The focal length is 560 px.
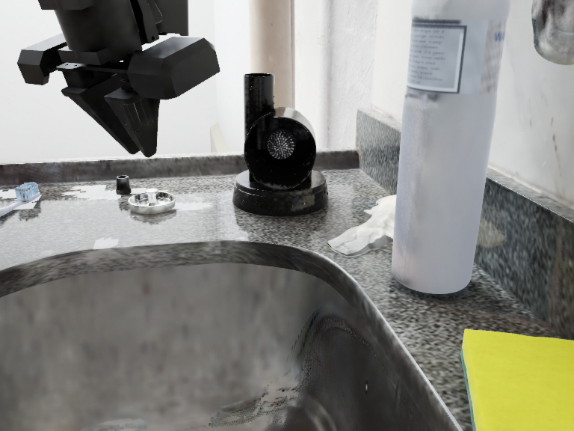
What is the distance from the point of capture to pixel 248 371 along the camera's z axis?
19.97 inches

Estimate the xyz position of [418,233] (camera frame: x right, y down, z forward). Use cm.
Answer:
(8.5, 1.2, 36.0)

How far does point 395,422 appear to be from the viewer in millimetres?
356

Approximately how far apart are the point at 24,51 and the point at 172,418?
1.129 feet

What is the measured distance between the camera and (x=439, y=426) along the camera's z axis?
0.891 feet

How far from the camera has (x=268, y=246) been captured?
1.489ft

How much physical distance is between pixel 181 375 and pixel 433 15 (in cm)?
36.3

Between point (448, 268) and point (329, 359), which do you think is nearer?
point (448, 268)

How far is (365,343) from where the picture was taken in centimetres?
41.0

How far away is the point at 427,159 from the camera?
342 millimetres

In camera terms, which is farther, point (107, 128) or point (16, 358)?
point (107, 128)

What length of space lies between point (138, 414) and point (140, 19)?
333 mm

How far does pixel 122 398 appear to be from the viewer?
1.607 feet

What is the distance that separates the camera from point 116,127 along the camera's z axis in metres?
0.488

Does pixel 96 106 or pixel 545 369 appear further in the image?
pixel 96 106

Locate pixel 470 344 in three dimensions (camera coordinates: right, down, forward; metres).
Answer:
(0.095, 0.067, 0.288)

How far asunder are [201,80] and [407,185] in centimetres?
17.3
